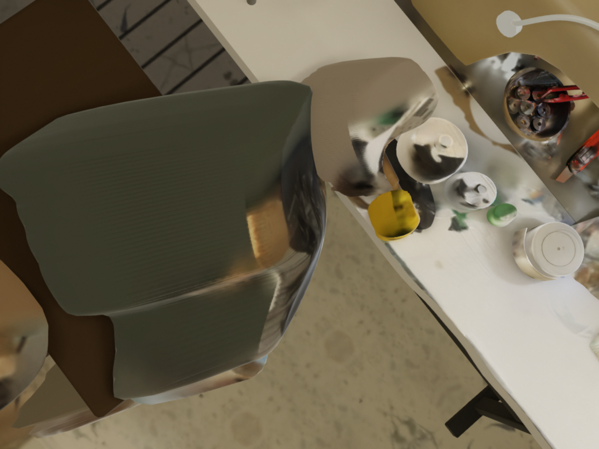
> Give the depth of the short yellow cylinder located at (399, 208) relative to the camera.
Roughly 74.6cm.
> i need the depth for the orange box cutter located at (582, 153)
Roughly 89.0cm.
> For the log: distance between the spot at (285, 315) and the small round knobbed disc located at (469, 186)?
Roughly 31.3cm.
> Distance from the grey-beige bag located at (395, 107) to the short yellow cylinder located at (399, 208)?
Roughly 14.6cm.
> the depth at the small round knobbed disc located at (469, 186)?
Roughly 82.4cm.
> In this picture, how far from the camera is the grey-beige bag located at (395, 107)?
Roughly 79.3cm.
